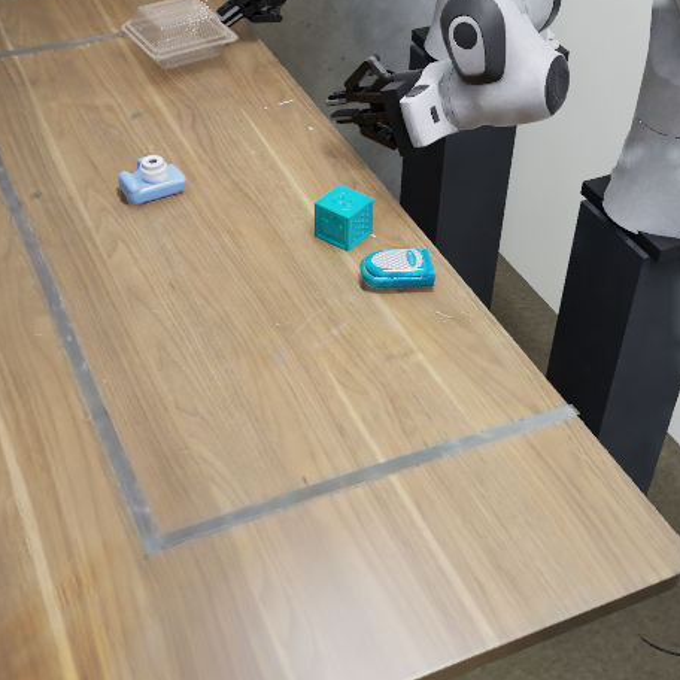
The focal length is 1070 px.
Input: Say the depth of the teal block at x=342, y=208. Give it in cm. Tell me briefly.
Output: 132 centimeters.
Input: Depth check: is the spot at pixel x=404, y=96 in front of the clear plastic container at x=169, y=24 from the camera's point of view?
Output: yes
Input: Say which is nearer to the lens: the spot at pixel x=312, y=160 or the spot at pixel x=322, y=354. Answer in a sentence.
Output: The closer one is the spot at pixel x=322, y=354.
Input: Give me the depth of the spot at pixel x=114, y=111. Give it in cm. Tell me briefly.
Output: Depth: 159 centimeters.
